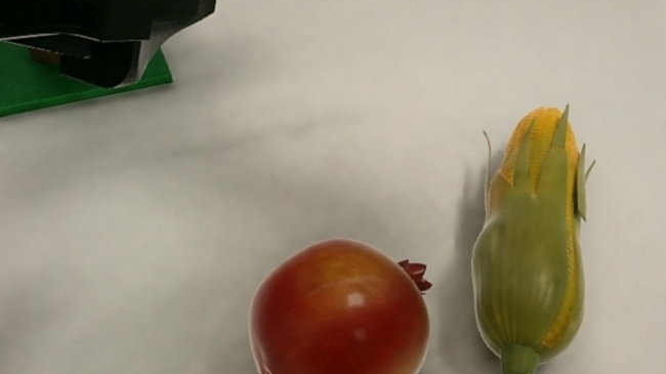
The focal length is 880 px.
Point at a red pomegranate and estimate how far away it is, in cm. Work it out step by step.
Position in the image: (327, 364)
Edge pixels: (249, 324), (430, 331)
Apparent size = sqrt((430 - 249)**2 + (331 - 324)**2) = 181 px
Real size ~ 7.5 cm
Distance = focal length * real size / apparent size = 880 * 7.5 / 181 = 36.5 cm
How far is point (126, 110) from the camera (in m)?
0.55
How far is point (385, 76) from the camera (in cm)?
58.3
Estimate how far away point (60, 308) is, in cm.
43.6
